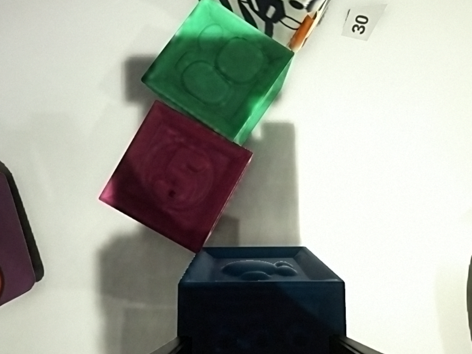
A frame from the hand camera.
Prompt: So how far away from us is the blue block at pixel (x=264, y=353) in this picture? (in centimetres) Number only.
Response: 9.1

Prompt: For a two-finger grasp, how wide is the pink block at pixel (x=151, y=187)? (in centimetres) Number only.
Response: 5.4

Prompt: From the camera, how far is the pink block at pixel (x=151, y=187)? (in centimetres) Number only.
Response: 13.4

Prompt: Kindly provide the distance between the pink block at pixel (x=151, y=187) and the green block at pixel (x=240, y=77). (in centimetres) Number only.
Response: 6.9

